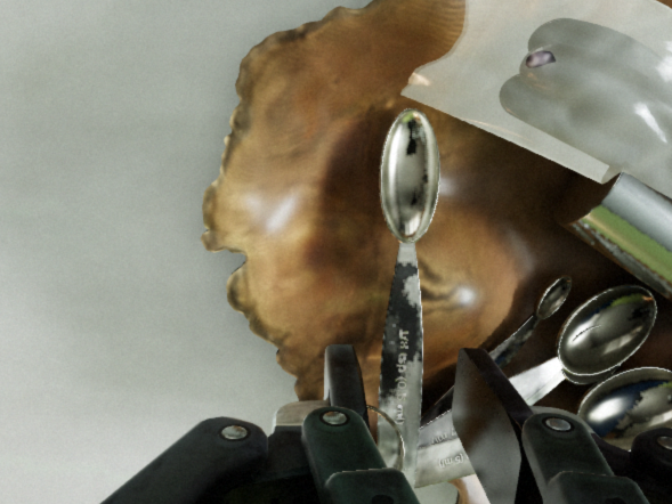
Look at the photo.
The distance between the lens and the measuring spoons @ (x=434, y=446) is 219 millimeters.
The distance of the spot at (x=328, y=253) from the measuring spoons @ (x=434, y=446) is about 75 millimeters.
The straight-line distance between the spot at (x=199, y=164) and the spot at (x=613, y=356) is 169 millimeters.
